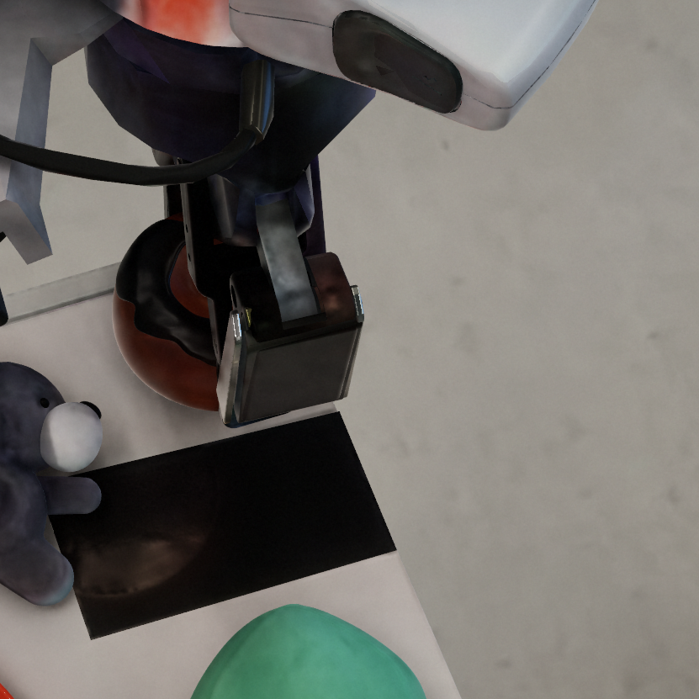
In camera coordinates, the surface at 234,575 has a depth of 802 millimeters.
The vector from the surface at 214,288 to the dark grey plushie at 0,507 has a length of 90 millimeters.
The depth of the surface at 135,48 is 670 millimeters.
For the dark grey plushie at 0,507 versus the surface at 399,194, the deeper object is the surface at 399,194.
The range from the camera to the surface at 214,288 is 749 millimeters.
